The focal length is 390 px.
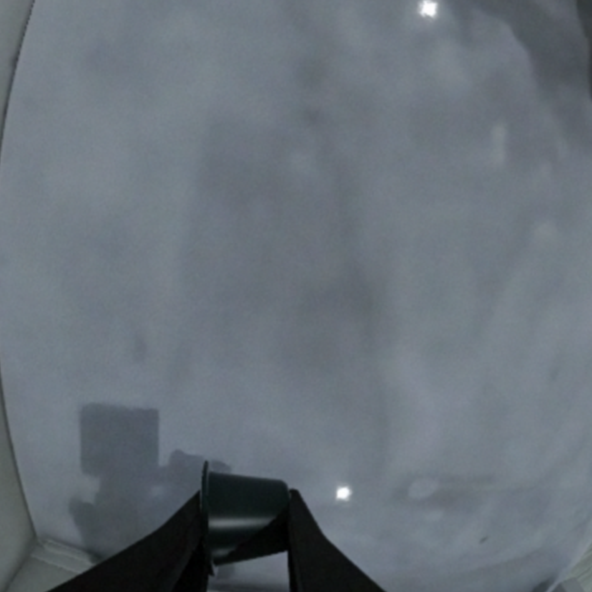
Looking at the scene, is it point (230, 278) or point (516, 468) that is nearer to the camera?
point (230, 278)

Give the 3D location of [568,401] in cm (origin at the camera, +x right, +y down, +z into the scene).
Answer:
(17.4, 6.7, 19.9)

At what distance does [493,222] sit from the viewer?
0.172 meters

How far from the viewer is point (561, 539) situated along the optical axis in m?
0.237

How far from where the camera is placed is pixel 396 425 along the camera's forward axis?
195 mm

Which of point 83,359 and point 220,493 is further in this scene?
point 83,359

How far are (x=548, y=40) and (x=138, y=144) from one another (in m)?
0.224

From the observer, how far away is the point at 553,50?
15.0 centimetres

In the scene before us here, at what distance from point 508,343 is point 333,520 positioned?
0.146 meters

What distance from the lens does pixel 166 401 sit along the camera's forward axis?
18.7 centimetres

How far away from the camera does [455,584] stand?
238mm

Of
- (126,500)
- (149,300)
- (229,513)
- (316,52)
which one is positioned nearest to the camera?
(229,513)

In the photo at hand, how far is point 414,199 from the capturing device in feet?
0.552

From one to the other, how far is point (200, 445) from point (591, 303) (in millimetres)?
239

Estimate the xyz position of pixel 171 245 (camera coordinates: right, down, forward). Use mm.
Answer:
(-57, -23, 169)

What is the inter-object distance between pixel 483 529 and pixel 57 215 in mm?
333

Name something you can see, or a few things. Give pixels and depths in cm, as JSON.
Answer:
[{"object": "dark capsule", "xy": [240, 518], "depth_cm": 9.6}]

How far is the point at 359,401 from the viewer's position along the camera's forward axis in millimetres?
190
